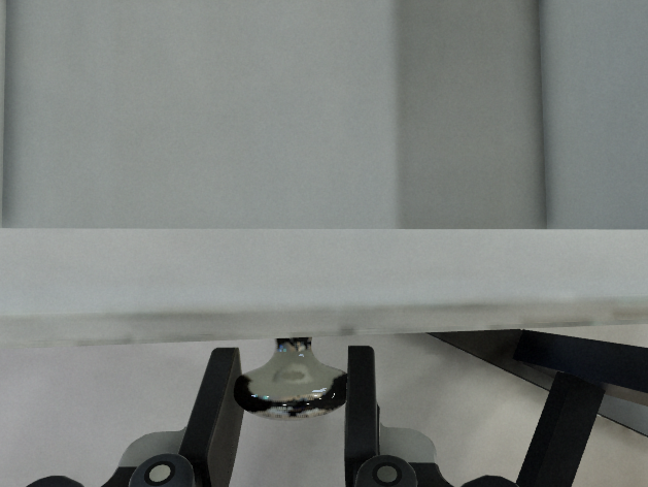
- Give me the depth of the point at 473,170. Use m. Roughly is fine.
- 0.22 meters
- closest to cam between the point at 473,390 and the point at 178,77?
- the point at 178,77
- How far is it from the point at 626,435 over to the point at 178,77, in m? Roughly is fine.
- 1.10 meters
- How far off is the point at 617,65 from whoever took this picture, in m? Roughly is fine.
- 0.18 meters
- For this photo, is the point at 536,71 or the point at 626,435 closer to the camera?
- the point at 536,71
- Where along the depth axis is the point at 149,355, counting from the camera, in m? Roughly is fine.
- 0.89 meters
